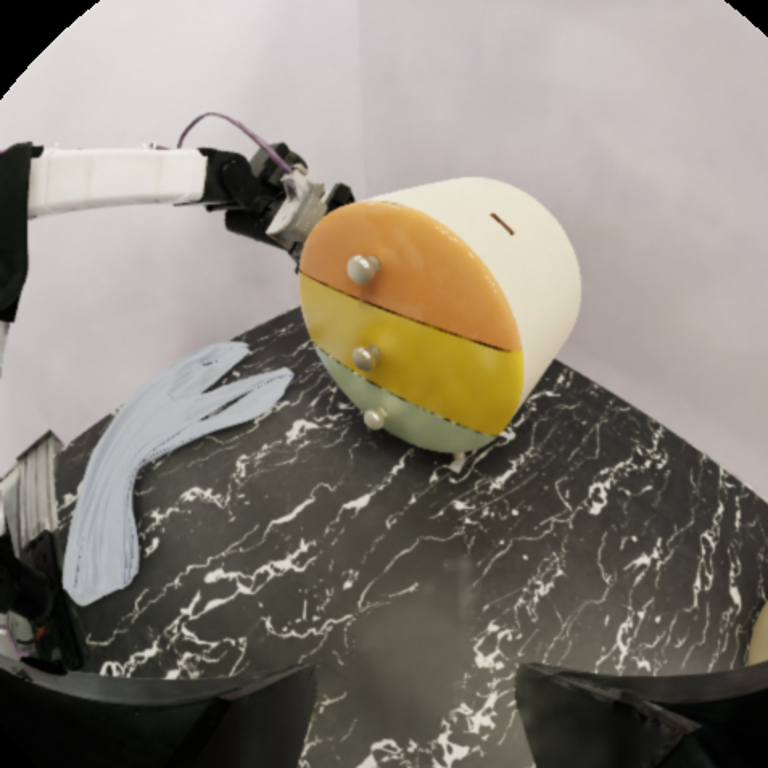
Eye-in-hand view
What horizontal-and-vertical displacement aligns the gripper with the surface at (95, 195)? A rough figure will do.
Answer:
10 inches to the left, then 9 inches up
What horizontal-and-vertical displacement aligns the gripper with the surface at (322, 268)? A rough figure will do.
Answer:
3 inches to the left, then 6 inches up
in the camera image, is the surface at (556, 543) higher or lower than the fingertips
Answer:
higher
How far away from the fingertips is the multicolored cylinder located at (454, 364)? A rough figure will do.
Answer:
8 inches
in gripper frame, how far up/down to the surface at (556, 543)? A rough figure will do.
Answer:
4 inches down
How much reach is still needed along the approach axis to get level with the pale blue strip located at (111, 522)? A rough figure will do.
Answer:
7 inches
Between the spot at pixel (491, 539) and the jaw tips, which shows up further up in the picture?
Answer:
the spot at pixel (491, 539)
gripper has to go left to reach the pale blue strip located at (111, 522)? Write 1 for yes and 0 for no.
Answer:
1
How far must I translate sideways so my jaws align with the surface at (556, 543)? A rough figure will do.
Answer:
5 inches to the right
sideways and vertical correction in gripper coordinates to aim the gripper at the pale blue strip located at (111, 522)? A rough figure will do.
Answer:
13 inches to the left, then 4 inches down
